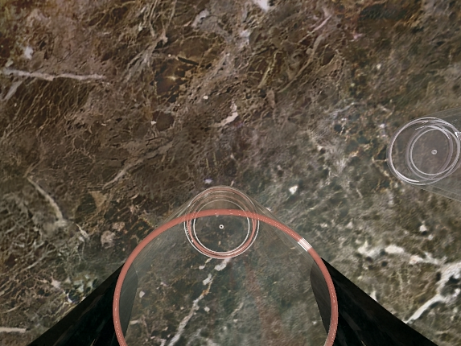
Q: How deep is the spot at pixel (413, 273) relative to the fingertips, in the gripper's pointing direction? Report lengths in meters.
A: 0.041 m ahead.
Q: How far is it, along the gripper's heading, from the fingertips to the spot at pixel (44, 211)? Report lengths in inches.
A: 2.4 in from the fingertips.
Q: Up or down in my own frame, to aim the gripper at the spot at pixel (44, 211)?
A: The gripper should go down.
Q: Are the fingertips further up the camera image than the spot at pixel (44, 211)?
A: No.
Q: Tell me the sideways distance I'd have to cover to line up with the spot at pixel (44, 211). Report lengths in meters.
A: About 0.151 m to the left.
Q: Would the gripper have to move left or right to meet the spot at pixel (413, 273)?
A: Should be right.
